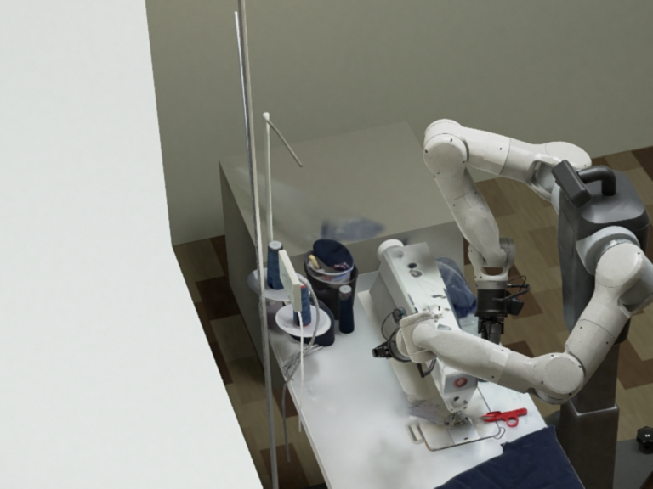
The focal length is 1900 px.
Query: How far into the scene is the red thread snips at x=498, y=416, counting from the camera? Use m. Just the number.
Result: 4.54
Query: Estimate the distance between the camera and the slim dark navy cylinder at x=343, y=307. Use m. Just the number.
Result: 4.75
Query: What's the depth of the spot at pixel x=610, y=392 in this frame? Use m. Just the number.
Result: 4.65
